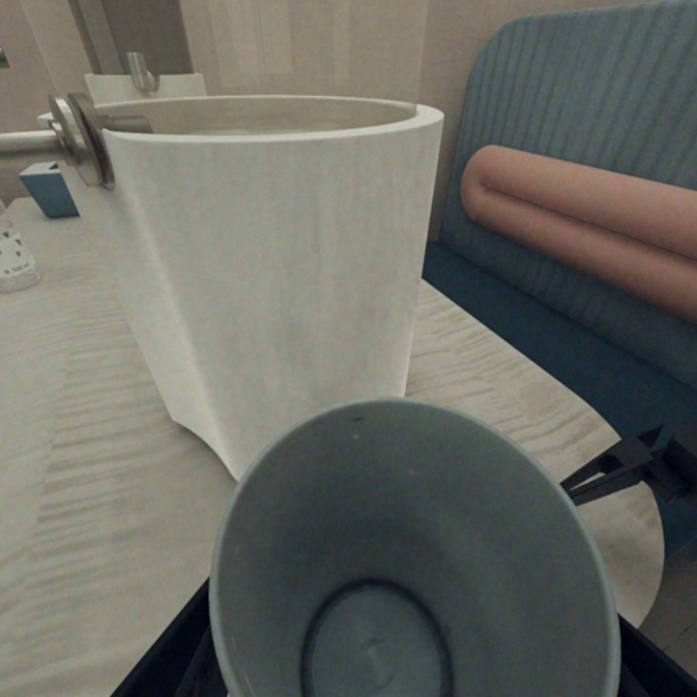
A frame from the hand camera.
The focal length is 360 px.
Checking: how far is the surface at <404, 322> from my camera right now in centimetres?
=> 22.6 cm.
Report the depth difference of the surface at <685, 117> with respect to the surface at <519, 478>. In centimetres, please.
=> 62.8 cm.
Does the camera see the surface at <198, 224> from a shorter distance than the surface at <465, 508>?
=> No.
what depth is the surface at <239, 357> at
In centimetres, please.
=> 18.1 cm.
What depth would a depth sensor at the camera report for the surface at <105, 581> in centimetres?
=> 22.8 cm.
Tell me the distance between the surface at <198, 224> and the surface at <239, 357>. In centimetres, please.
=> 6.7 cm.
